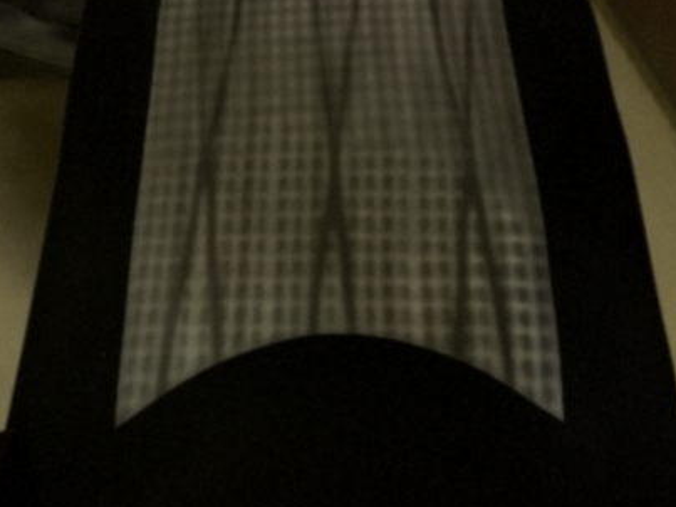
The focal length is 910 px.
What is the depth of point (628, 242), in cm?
12.5
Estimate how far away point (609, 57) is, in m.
0.511
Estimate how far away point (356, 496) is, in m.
0.109
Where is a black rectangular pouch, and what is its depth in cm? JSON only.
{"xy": [403, 167], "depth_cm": 13.0}
